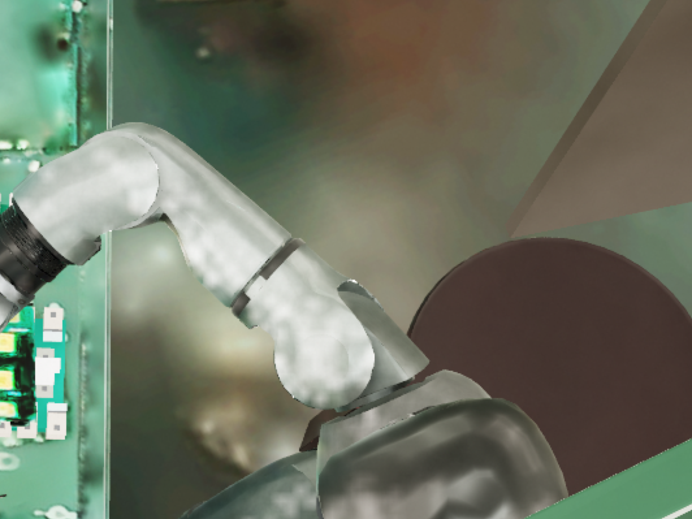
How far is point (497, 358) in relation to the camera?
87.11 inches

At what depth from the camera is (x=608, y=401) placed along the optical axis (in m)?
2.217

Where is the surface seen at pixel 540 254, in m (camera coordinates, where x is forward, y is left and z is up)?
(2.262, -0.194, 0.005)

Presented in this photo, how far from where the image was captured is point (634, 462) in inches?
86.55

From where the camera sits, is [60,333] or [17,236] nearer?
[17,236]

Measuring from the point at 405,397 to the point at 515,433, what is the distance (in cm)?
19.7

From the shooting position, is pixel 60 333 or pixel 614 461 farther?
pixel 614 461

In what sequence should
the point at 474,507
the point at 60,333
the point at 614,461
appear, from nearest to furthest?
the point at 474,507 → the point at 60,333 → the point at 614,461

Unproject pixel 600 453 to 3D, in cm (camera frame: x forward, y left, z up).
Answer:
(219.6, -24.6, -18.8)

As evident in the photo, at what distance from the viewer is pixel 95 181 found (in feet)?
4.889

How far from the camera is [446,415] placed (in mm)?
1287

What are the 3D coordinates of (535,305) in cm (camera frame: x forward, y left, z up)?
(224.1, -18.7, -4.5)

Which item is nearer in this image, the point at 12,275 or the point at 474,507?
the point at 474,507

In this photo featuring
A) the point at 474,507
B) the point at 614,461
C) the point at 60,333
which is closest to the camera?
the point at 474,507

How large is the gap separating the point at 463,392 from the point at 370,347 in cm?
6.8

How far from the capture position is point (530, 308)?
2238 mm

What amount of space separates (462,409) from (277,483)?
593mm

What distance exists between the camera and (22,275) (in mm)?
1508

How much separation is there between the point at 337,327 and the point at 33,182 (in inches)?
8.96

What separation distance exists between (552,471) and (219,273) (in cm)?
30.5

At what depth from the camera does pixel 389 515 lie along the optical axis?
1.261 m

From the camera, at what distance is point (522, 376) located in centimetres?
221.0

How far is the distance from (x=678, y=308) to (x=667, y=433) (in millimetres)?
132
